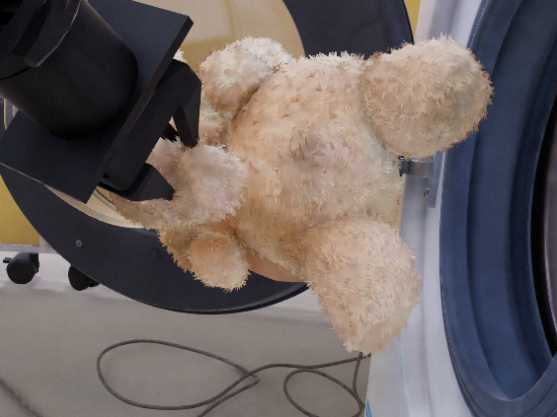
Q1. Quick sanity check: the beige plush toy at [290, 204] more than 600 millimetres out from the camera? Reply YES or NO.
A1. NO

Q2. Is it the case that the spot at pixel [120, 296] is closer to the camera than the spot at pixel [76, 58]? Reply YES or NO.
A2. NO

Q3. Looking at this photo, is the spot at pixel [133, 270] or the spot at pixel [225, 211] farther from where the picture was taken? Tell me briefly.
A3. It would be the spot at pixel [133, 270].

Q4. Find out if the spot at pixel [243, 81] is farther than 300 millimetres from the camera
Reply YES or NO.
A4. YES

Q5. Guess how far the spot at pixel [36, 190] is from the lens. Tell me briefly.
A5. Approximately 824 millimetres.

Q6. So how far away from us is the spot at pixel [275, 108] in this picture? Tell me briefly.
A6. I'd say 448 millimetres.

